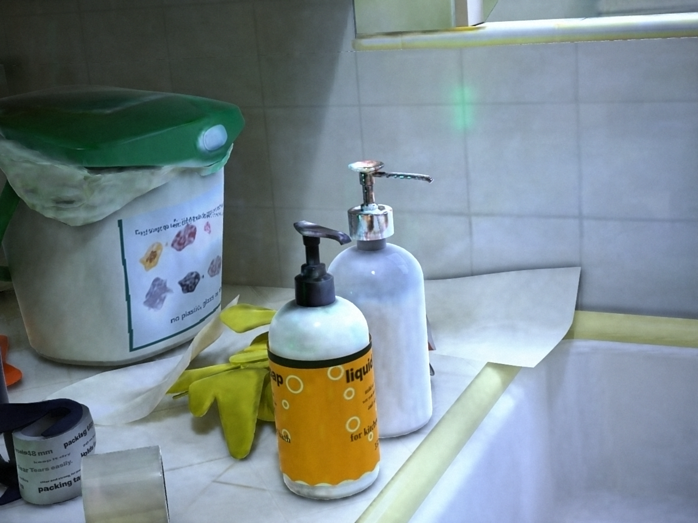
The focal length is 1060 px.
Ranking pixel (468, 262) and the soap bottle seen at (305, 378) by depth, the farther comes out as pixel (468, 262).
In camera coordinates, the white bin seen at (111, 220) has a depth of 90.7 centimetres.
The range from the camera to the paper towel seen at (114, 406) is 88.1 centimetres.
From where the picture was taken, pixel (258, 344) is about 91.9 centimetres away.
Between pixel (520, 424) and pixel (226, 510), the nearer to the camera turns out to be pixel (226, 510).
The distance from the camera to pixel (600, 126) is 96.1 centimetres.
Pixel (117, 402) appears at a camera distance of 88.8 centimetres.
